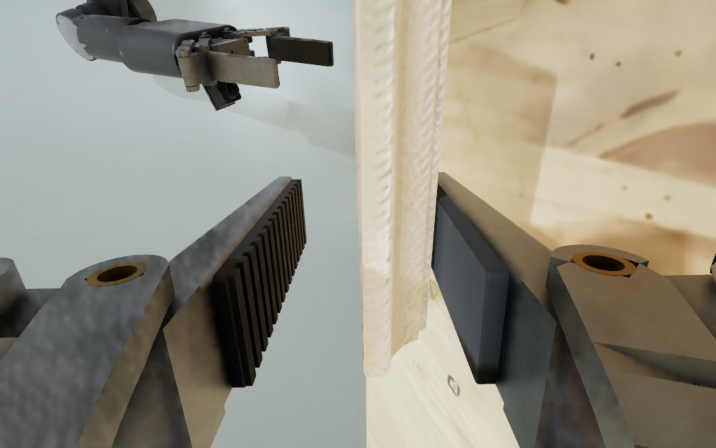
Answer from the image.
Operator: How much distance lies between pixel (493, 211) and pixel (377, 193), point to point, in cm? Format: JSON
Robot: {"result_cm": 2.3}
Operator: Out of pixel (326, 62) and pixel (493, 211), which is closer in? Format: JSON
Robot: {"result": "pixel (493, 211)"}
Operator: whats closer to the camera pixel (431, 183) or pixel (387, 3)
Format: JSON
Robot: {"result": "pixel (387, 3)"}
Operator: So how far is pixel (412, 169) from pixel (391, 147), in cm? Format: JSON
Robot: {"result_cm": 1.0}
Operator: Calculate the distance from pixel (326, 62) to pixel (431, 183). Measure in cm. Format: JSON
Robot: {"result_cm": 30.7}
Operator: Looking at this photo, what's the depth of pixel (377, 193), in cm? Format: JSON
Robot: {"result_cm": 7.5}
